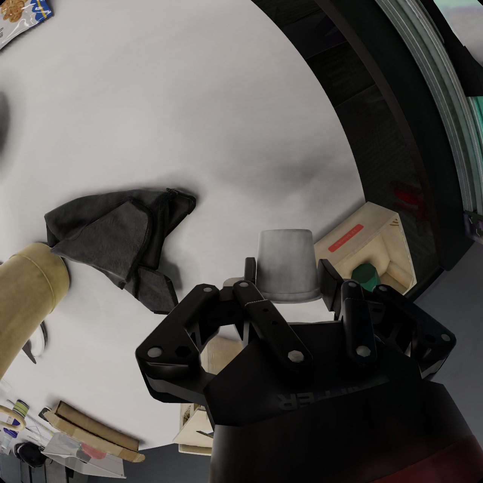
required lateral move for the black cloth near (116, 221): left
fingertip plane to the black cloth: 5.4 cm
